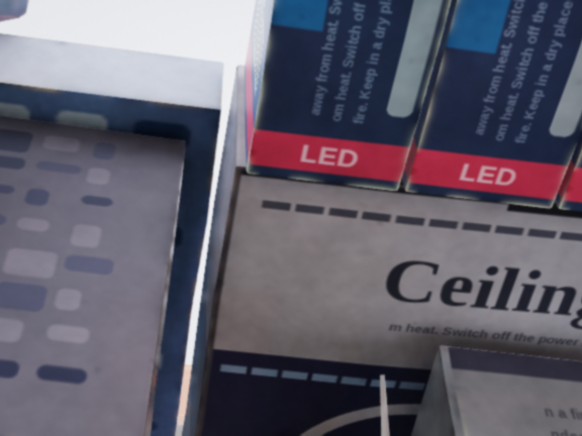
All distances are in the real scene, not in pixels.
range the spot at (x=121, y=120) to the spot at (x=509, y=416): 0.135 meters
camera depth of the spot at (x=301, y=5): 0.235 meters
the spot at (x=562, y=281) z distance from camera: 0.293 meters
